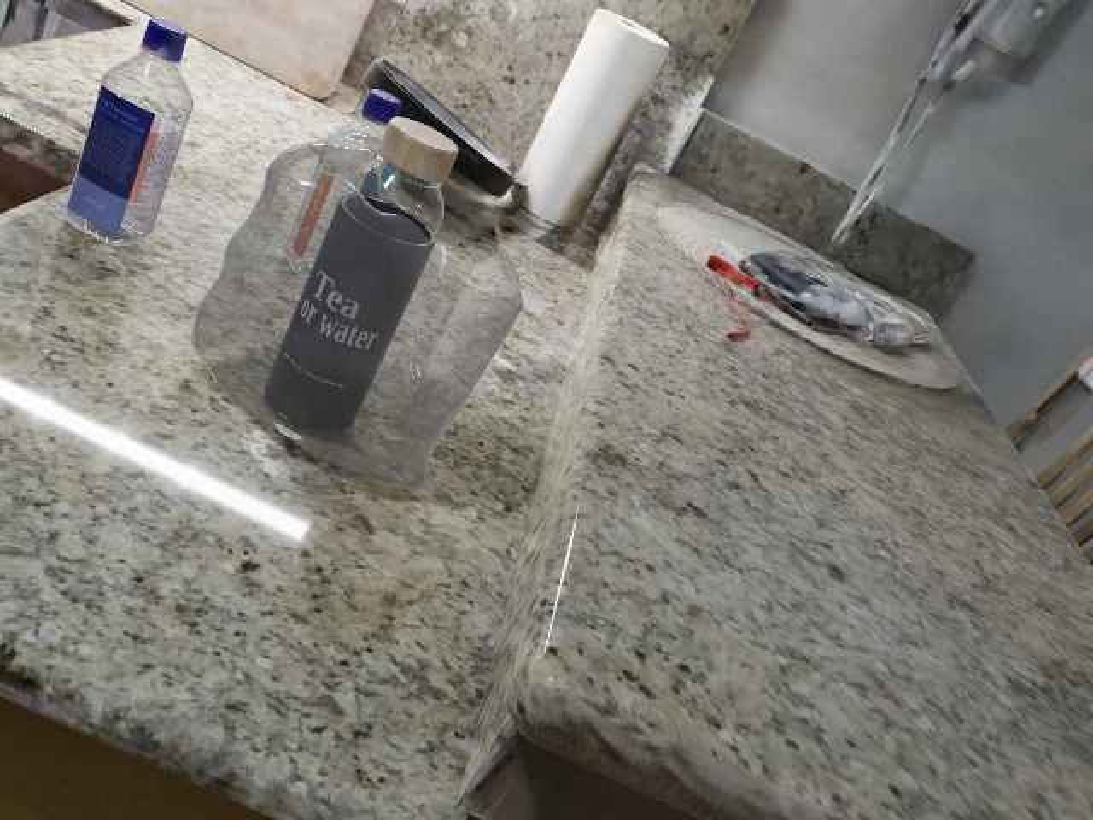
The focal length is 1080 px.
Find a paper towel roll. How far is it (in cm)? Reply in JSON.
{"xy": [586, 156], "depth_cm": 143.1}
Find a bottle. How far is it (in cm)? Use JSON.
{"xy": [390, 181], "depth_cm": 71.5}
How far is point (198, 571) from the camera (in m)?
0.619
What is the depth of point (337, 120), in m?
1.479
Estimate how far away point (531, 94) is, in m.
1.570
